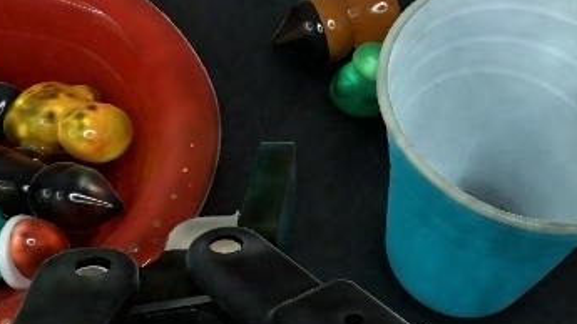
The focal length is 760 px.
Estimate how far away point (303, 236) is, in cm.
32.4
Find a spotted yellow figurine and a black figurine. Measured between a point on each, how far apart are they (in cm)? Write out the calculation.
Spotted yellow figurine: pixel (99, 137), depth ≈ 29.7 cm
Black figurine: pixel (69, 196), depth ≈ 27.7 cm
Offset in the image plane ≈ 2.2 cm
Depth offset = 29.7 − 27.7 = 2.0 cm
Straight-line distance = √(offset in the image plane² + depth offset²) = √(2.2² + 2.0²) = 3.0 cm
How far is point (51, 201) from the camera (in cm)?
27.7
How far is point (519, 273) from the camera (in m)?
0.259
